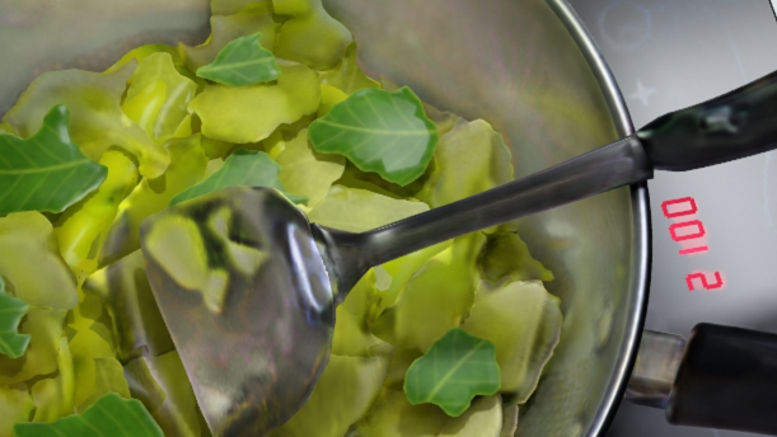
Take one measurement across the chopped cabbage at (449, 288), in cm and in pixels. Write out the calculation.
Real span ≈ 6.5 cm
Edges: (372, 333), (526, 244)
Apparent span = √((526 − 372)² + (333 − 244)²) = 178 px
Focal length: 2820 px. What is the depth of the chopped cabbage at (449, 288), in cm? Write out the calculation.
Depth = focal length × real span ÷ apparent span = 2820 × 6.5 ÷ 178 = 103.0 cm
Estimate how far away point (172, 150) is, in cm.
100.9
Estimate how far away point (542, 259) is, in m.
1.000
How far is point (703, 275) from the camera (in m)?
1.011
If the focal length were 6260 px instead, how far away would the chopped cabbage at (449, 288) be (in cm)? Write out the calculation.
Depth = focal length × real span ÷ apparent span = 6260 × 6.5 ÷ 178 = 228.6 cm
